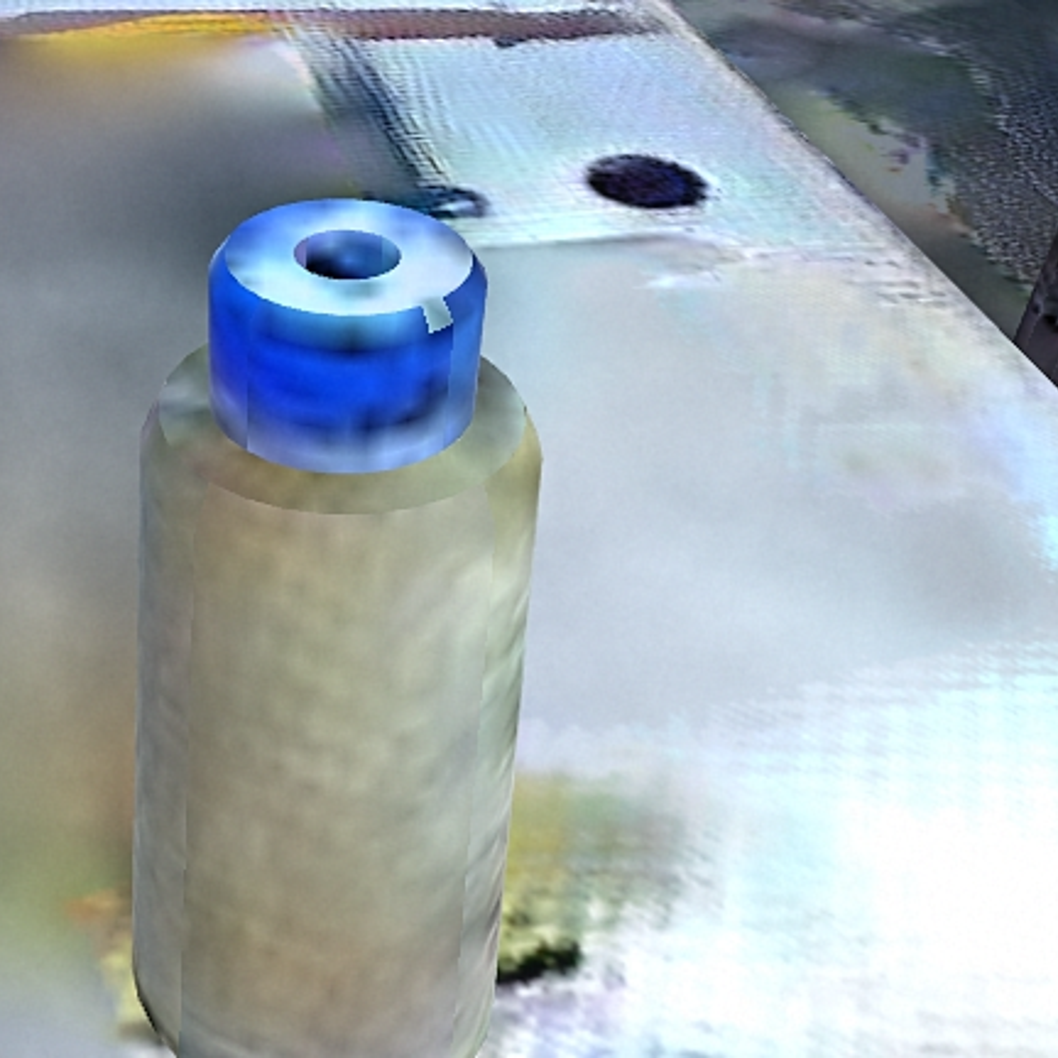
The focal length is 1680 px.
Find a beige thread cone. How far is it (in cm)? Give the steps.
Position in the image: (353, 669)
Edge pixels: (137, 625), (526, 634)
Apparent size = sqrt((526 - 137)**2 + (634 - 625)**2) = 389 px
Physical size ~ 4.9 cm
Depth = focal length * physical size / apparent size = 1680 * 4.9 / 389 = 21.2 cm
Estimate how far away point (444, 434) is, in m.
0.191
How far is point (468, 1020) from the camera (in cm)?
23.7
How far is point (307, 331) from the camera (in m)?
0.182
